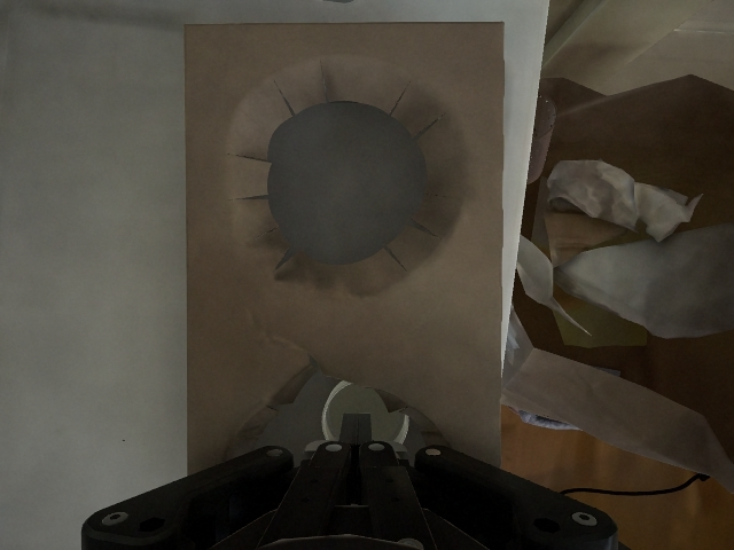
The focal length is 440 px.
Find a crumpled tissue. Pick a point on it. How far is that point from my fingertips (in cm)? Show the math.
Where the fingertips would meet: at (357, 435), depth ≈ 19.0 cm
Crumpled tissue: at (595, 187), depth ≈ 42.8 cm
Forward = object depth − fingertip depth = 42.8 − 19.0 = 23.8 cm
Right of the fingertips ≈ 22.7 cm
Down from the fingertips ≈ -15.5 cm
Total distance = √(forward² + right² + down²) = √(23.8² + 22.7² + (-15.5)²) = 36.4 cm
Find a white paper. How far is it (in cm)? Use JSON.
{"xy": [676, 276], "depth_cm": 40.2}
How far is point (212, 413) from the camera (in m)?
0.15
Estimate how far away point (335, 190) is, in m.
0.22
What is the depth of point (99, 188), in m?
0.22
